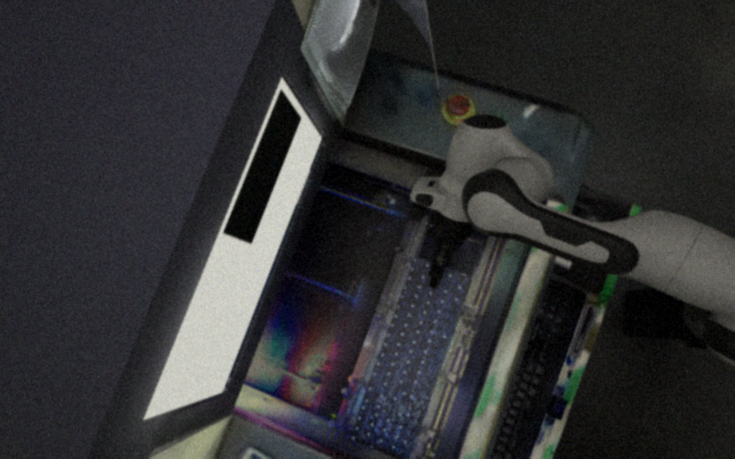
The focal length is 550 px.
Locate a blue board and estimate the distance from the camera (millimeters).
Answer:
[393, 421], 1051 millimeters

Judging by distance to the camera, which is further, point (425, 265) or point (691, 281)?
point (425, 265)

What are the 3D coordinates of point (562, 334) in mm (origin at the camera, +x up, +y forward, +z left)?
(-223, 1161, -413)

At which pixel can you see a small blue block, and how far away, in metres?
(558, 409), 1.116 metres

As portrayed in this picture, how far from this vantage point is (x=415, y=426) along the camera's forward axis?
104.4 cm

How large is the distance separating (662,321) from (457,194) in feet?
3.00

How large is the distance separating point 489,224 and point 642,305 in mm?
1082

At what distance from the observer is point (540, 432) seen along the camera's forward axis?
3.732 ft

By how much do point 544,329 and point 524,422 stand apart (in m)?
0.20

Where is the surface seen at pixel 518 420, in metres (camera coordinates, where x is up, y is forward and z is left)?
(-0.399, 1.142, -0.315)

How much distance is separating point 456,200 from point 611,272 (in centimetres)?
27.5

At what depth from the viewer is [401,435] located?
1.04m

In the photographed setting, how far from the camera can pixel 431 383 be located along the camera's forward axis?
3.454 ft

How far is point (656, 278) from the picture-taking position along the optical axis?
0.76 metres

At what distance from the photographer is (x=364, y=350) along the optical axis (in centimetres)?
107.6

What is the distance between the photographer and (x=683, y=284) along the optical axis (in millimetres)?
739

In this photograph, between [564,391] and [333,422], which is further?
[564,391]

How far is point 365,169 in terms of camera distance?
1148 mm

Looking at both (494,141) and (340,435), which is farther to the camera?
(340,435)
